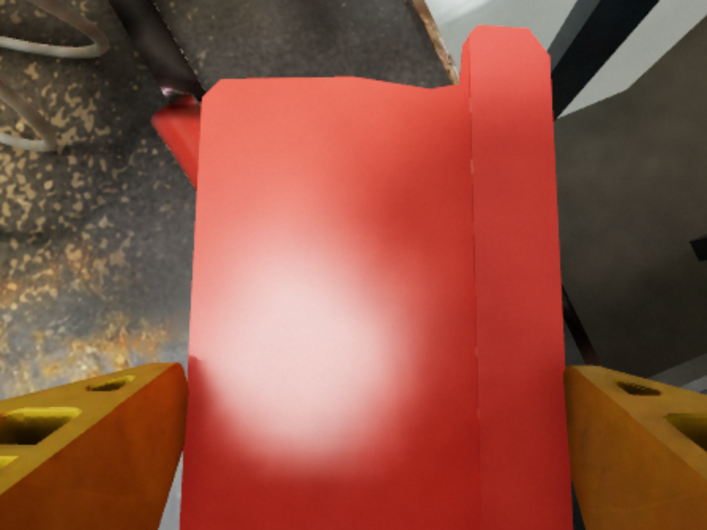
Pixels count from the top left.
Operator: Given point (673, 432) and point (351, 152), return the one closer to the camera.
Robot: Point (673, 432).
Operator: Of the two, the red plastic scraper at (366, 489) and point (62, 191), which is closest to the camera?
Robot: The red plastic scraper at (366, 489).
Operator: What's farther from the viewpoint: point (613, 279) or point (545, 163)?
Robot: Point (613, 279).
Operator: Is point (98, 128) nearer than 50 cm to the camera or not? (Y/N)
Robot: Y.
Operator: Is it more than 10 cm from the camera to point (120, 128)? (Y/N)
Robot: Y.
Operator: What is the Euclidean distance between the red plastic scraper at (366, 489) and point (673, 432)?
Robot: 5.3 cm.
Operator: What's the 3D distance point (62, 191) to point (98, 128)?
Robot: 3.8 cm.
